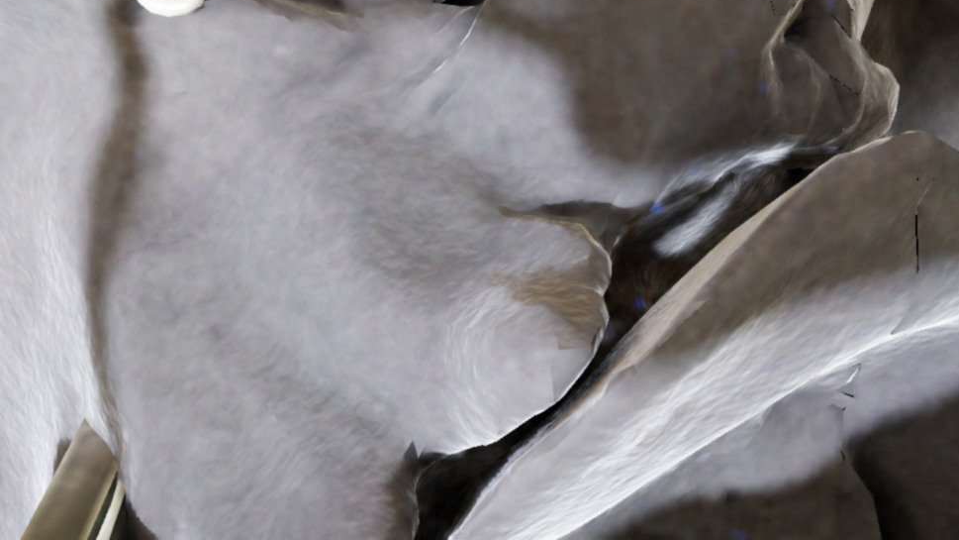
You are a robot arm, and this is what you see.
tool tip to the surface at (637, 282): 0.7 inches.
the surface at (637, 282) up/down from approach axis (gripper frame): Up 0.5 inches.
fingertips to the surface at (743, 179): 1.4 inches.
